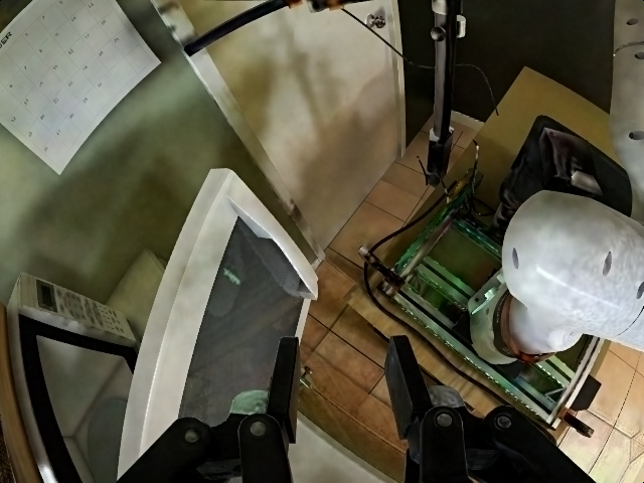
The straight-line distance between the surface at (92, 147) and the surface at (577, 152) is 964 mm.
The surface at (92, 147) sits 406 mm from the camera.
By my estimate, the surface at (577, 152) is 352 mm from the camera.
The distance from the camera to the surface at (191, 296) is 184 mm.
Looking at the surface at (314, 388) and the surface at (459, 380), what sits nearer the lens is the surface at (459, 380).
Along the camera's viewing axis, the surface at (152, 388) is 146 mm out.
The camera is separated from the surface at (534, 44) by 879 mm.
The distance of the surface at (191, 296) from the surface at (152, 388) is about 75 mm.
